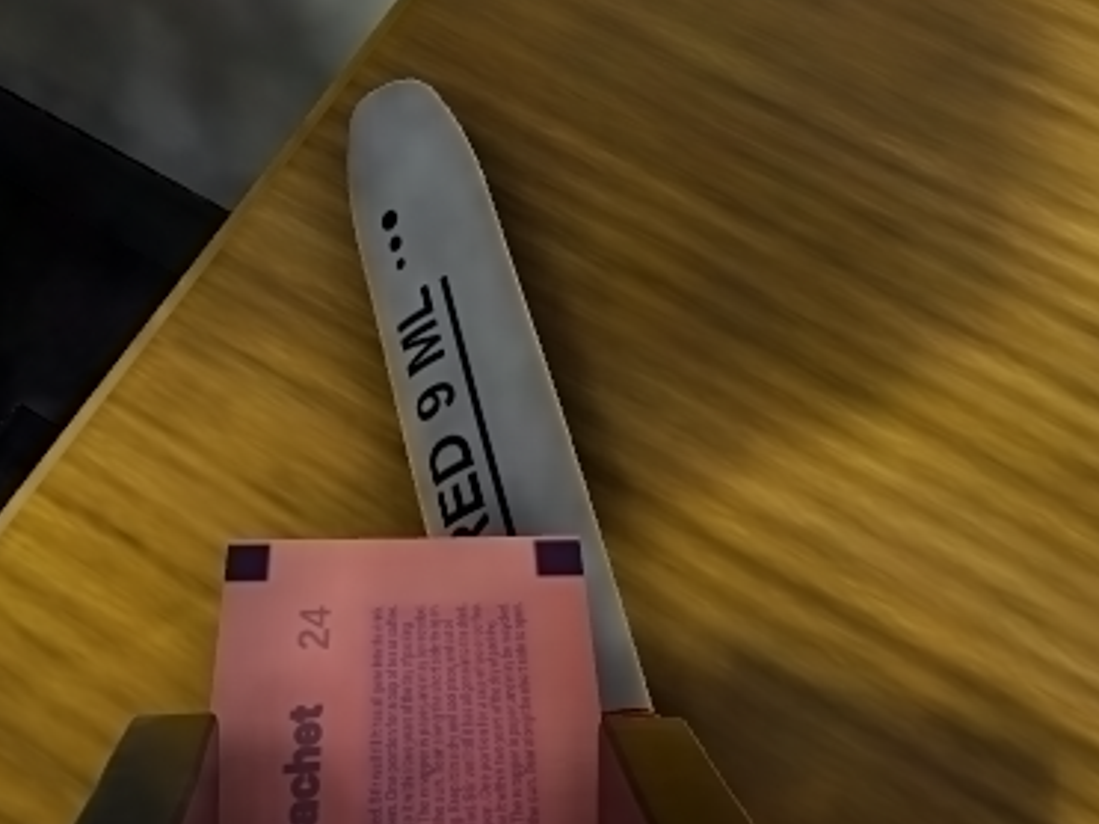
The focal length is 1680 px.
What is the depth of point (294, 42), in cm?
81.2
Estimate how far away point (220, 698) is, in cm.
14.9
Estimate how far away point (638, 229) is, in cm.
22.4
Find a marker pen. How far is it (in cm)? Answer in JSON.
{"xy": [413, 235], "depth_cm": 20.6}
